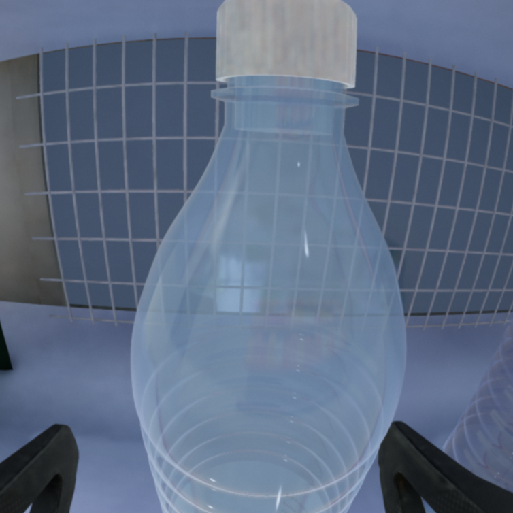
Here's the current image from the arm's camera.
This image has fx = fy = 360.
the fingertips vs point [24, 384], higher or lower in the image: lower
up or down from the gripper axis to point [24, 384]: down
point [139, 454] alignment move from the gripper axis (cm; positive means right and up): (-8, -18)
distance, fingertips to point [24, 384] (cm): 34
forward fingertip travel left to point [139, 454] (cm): 12
